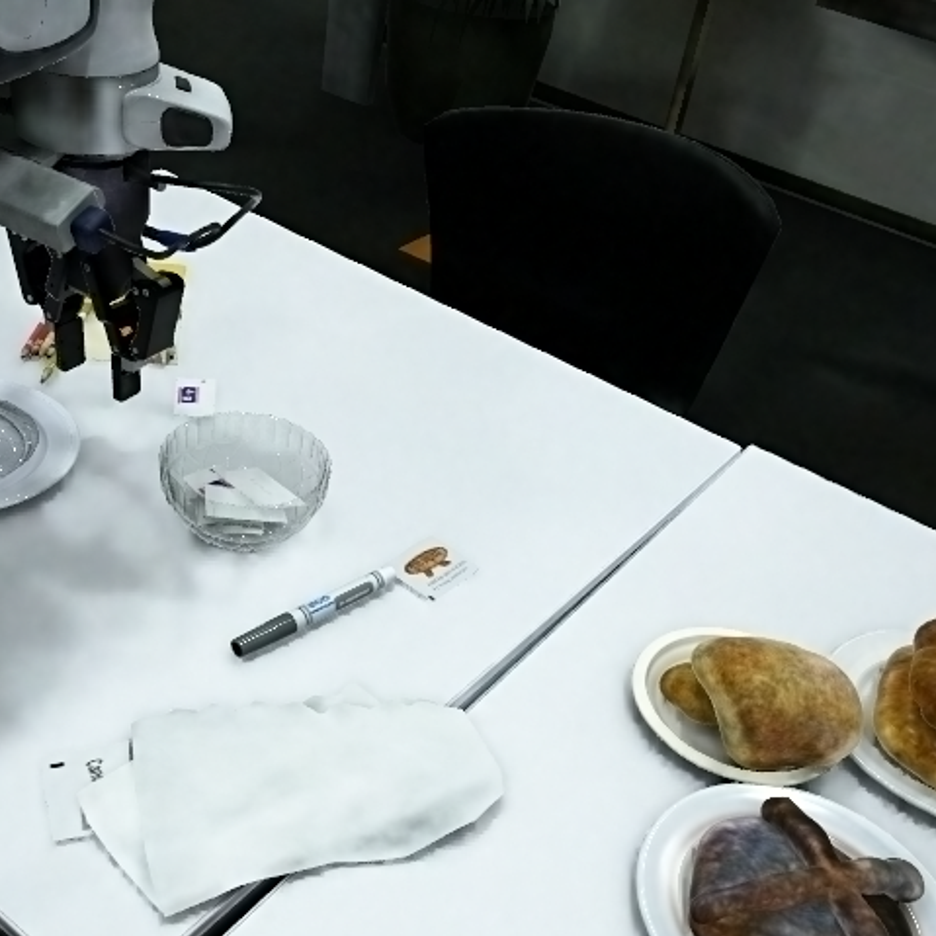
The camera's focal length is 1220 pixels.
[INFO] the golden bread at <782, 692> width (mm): 92
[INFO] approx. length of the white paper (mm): 242
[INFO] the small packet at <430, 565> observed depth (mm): 902
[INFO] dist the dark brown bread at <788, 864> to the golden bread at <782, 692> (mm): 108
